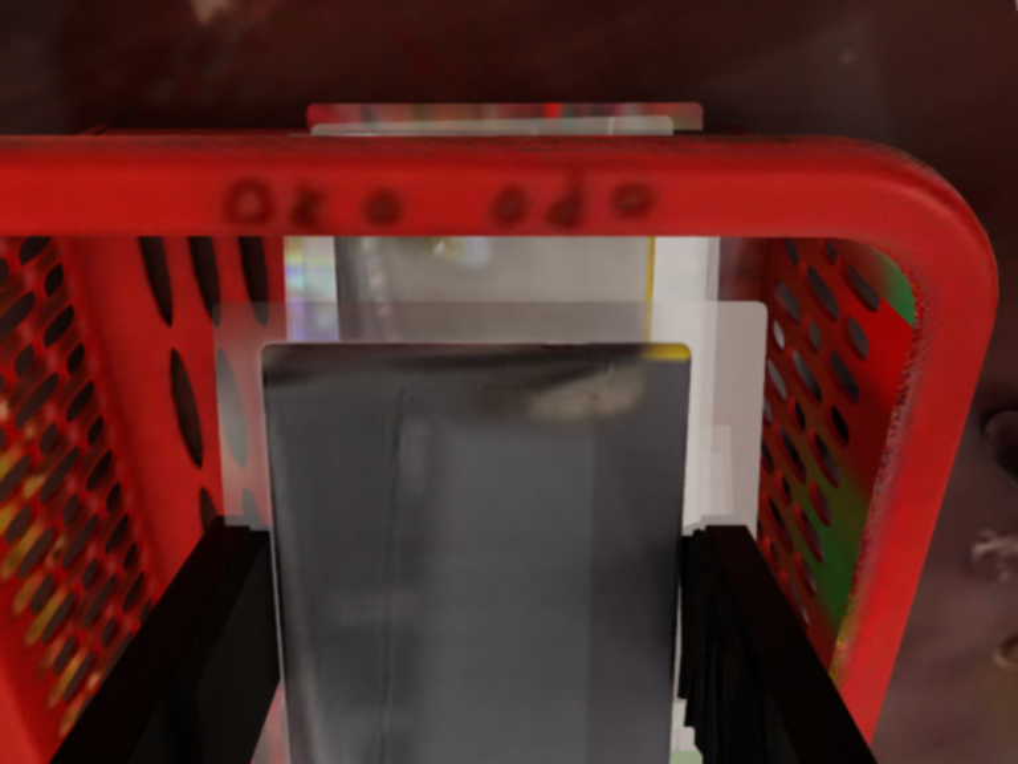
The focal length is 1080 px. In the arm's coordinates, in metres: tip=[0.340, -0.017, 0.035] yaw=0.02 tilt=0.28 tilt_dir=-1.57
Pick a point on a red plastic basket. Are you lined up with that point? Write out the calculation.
Red plastic basket: at (851, 624)
Spot straight below the gripper: (486, 424)
Error right in the picture: about 0.074 m
Error up in the picture: about -0.033 m
Picture right, in the arm's axes = (cos(yaw), sin(yaw)) = (cos(0.02), sin(0.02)) = (1.000, 0.020)
Picture up, in the arm's axes = (-sin(yaw), cos(yaw)) = (-0.020, 1.000)
Move = error right * picture right + error up * picture up = 0.074 * (1.000, 0.020) + (-0.033) * (-0.020, 1.000) = (0.075, -0.032) m
New position = tip + move = (0.340, -0.017) + (0.075, -0.032) = (0.415, -0.049) m
Length of the move = sqrt(0.075^2 + (-0.032)^2) = 0.082 m
Lined up (within 0.02 m)? 0.082 >= 0.02, so no
